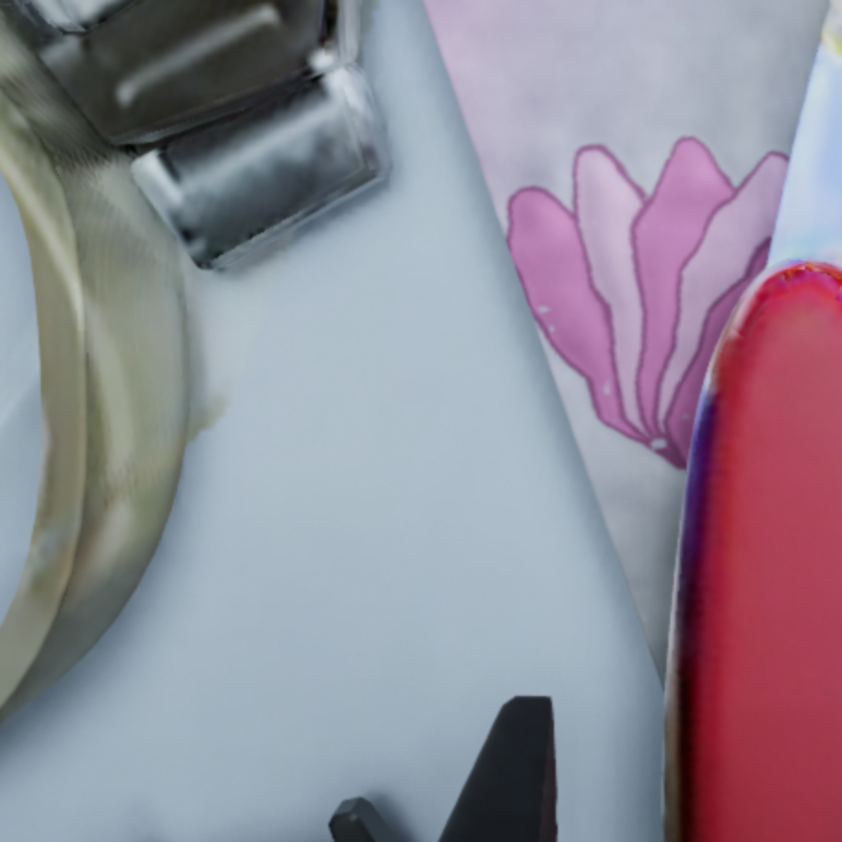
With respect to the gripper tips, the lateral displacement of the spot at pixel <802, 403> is 2mm to the right.
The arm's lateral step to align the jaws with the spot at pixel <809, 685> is 3mm to the right.
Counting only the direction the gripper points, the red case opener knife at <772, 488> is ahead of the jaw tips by 20mm.
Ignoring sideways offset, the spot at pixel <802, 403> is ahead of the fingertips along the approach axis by 23mm.
